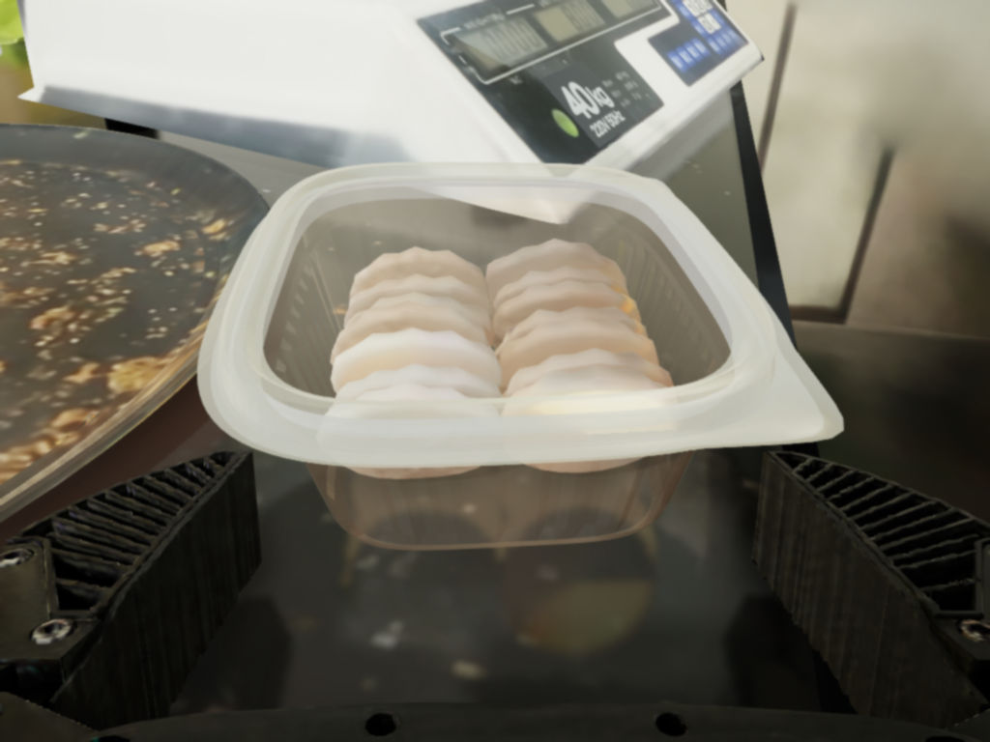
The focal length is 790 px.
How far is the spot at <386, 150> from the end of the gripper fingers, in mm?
203 mm
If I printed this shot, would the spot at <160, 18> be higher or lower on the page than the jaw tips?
higher
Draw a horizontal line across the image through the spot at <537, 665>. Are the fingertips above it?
yes
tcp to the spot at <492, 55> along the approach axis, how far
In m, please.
0.193 m
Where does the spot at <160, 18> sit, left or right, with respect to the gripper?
left
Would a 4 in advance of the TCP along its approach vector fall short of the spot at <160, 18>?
yes
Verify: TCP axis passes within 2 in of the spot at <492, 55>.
no
